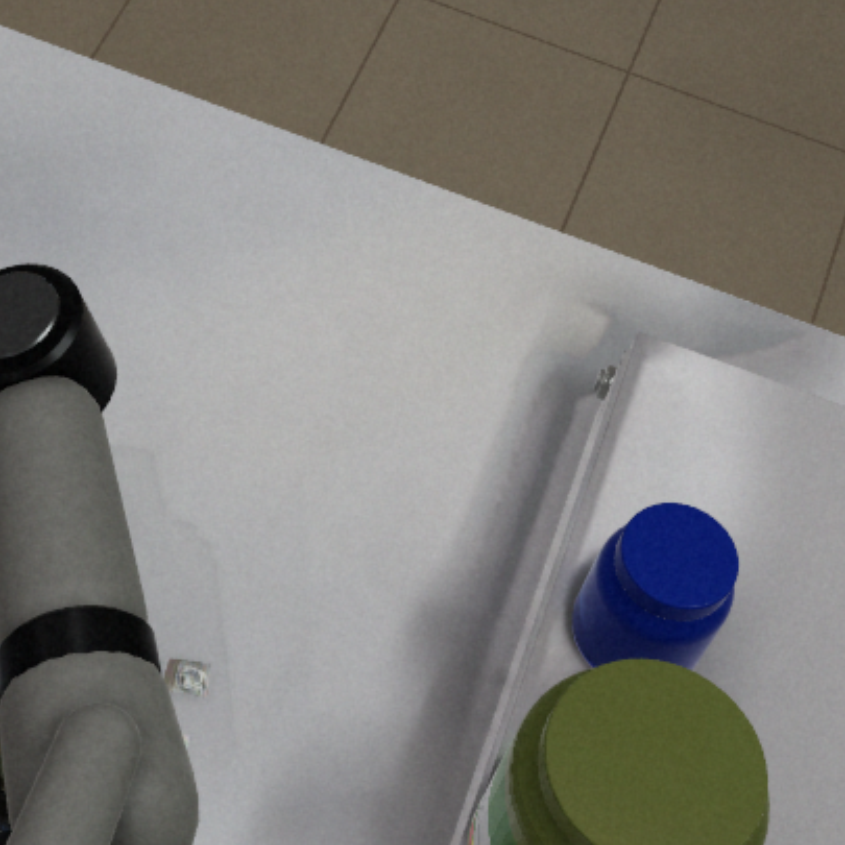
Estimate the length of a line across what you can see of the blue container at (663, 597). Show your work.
Actual span ≈ 7.0 cm
Edges: (594, 562), (721, 626)
Apparent span = √((721 - 594)² + (626 - 562)²) = 142 px
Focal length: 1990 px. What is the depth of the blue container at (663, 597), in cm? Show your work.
Depth = focal length × actual span / apparent span = 1990 × 7.0 / 142 = 98.1 cm
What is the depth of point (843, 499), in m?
1.136
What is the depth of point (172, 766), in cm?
73.2
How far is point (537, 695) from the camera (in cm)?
105.5
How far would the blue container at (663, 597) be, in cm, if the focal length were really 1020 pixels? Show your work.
Depth = focal length × actual span / apparent span = 1020 × 7.0 / 142 = 50.3 cm
